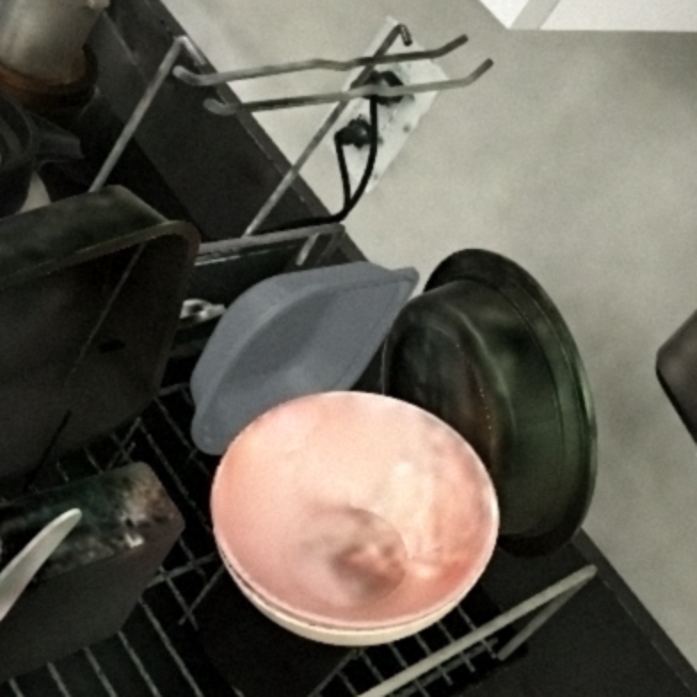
Question: How wide must the gripper open to fit around the pink bowl @ (372, 466)? Measure in millimeters.
Answer: 149

Question: Is it the pale knife @ (18, 566) or the dish rack @ (226, 283) that's farther from the camera?
Answer: dish rack

Question: Quick one: the pink bowl @ (372, 466) or the greyish cylindrical container @ (57, 24), which is farther out from the camera?
Answer: greyish cylindrical container

